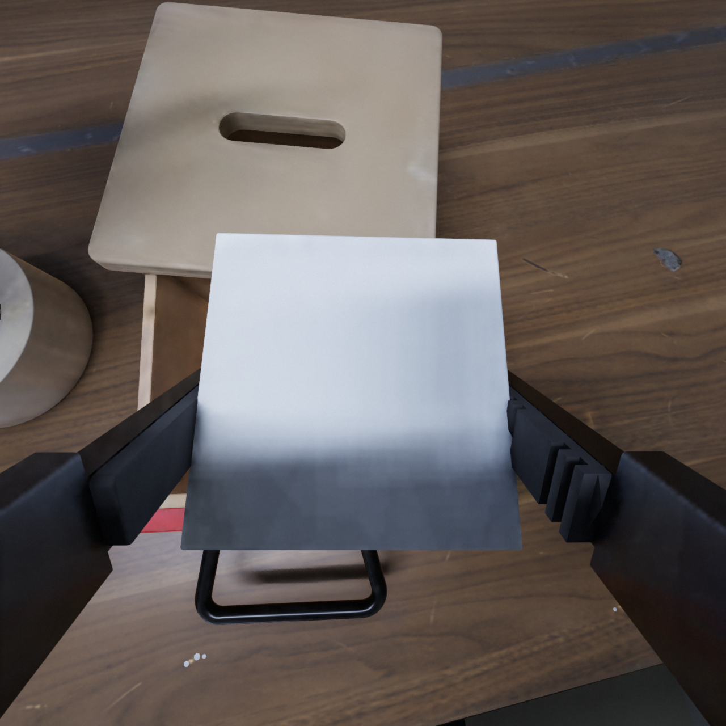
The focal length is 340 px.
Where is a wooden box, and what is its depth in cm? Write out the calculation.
Location: (334, 124)
Endpoints: (120, 135), (438, 163)
Apparent size = √((438 - 120)² + (163 - 135)²) = 319 px
Physical size ≈ 14.9 cm
Distance = focal length · physical size / apparent size = 340 · 14.9 / 319 = 15.9 cm
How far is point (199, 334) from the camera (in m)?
0.196
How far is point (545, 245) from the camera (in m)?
0.276
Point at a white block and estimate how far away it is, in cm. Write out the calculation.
Location: (291, 442)
Endpoints: (351, 235), (351, 550)
Apparent size = 550 - 235 = 315 px
Physical size ≈ 6.5 cm
Distance = focal length · physical size / apparent size = 340 · 6.5 / 315 = 7.0 cm
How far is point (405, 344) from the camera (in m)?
0.072
